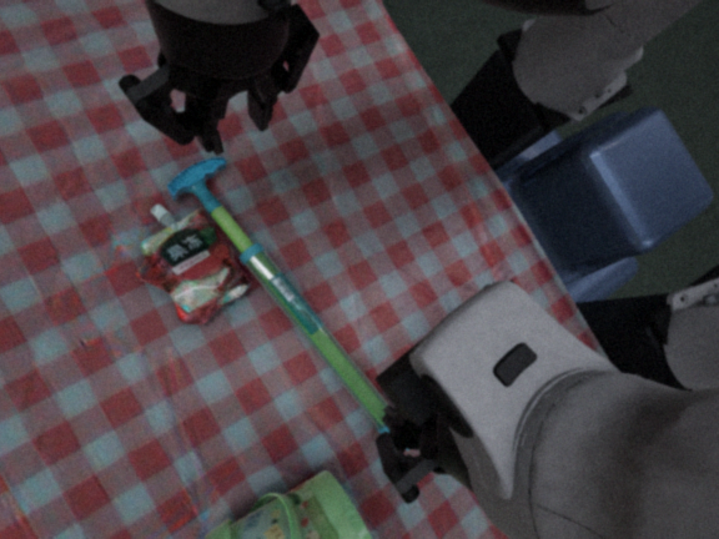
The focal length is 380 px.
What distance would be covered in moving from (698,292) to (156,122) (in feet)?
2.559

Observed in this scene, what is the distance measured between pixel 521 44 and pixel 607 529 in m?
0.676

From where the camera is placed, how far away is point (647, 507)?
0.102 meters

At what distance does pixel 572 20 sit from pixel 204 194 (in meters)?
0.531

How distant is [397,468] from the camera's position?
0.801ft

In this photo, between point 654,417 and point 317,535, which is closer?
point 654,417

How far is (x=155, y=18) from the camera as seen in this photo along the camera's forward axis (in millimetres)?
184

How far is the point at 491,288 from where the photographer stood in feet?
0.606

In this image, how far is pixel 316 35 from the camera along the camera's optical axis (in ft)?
0.866

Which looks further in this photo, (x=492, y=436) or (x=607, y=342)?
(x=607, y=342)

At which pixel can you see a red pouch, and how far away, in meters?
(180, 250), 0.404 meters

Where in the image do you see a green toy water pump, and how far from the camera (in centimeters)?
[318,342], 42.6 centimeters

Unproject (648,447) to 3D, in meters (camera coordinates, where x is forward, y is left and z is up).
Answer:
(0.110, -0.083, -0.052)

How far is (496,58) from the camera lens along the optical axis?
616 mm

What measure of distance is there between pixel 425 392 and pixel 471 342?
0.122 feet

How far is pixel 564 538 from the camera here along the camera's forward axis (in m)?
0.128

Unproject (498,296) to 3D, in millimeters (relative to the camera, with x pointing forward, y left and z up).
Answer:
(179, -65, -13)

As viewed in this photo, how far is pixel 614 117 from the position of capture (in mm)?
723
